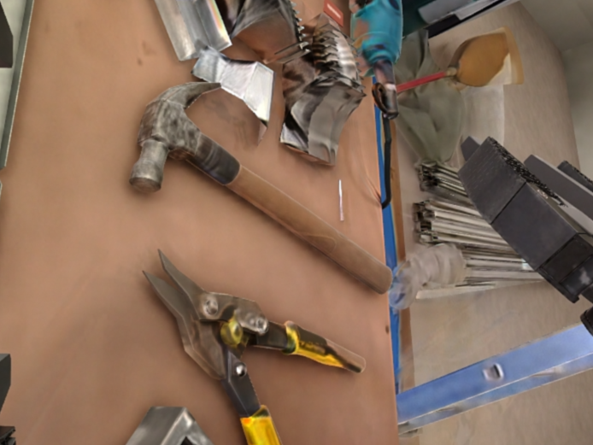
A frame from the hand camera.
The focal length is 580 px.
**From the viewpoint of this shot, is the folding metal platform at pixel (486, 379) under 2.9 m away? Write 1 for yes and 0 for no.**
1

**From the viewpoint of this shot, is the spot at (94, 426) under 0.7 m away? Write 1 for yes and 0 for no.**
1

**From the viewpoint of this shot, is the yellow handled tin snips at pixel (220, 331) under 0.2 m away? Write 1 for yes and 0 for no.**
0

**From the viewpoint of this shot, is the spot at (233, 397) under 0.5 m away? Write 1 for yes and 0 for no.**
1

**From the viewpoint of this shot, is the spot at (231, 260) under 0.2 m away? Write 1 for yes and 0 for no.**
0

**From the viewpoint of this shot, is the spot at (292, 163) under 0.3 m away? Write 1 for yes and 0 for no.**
0

